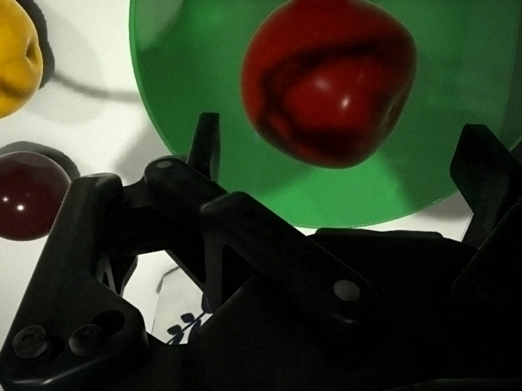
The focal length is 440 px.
Question: The spot at [440, 202]: how far in front of the fingers, along the direction the hand points?
Answer: 90 millimeters

Question: Give me the fingertip distance to the spot at [278, 115].
Answer: 24 millimeters

Question: Do we move right or left to line up with the spot at [151, 322]?
Answer: left

Question: is the spot at [440, 202] left of the jaws
True or false?
Answer: false

Question: Would the gripper still be short of the spot at [151, 322] after advancing 50 millimeters in the direction it points? True or false?
Answer: true

